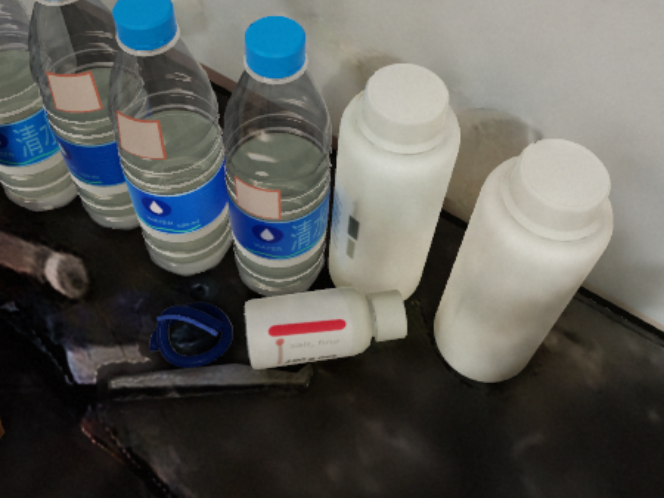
the surface at (341, 234) z-depth: 44.4 centimetres.
camera range to the standing water bottle near (186, 154): 39.1 centimetres.
the tall white bottle near (490, 314)-the surface at (337, 251) closer to camera: The tall white bottle near (490, 314).
depth to the grey flat strip near (247, 380): 47.0 centimetres.
the surface at (577, 157) observed depth: 34.0 centimetres.
larger camera distance the surface at (353, 331) or the surface at (543, 296): The surface at (353, 331).
depth at the surface at (353, 284): 47.9 centimetres.
the surface at (399, 299) depth from viewpoint: 46.4 centimetres.
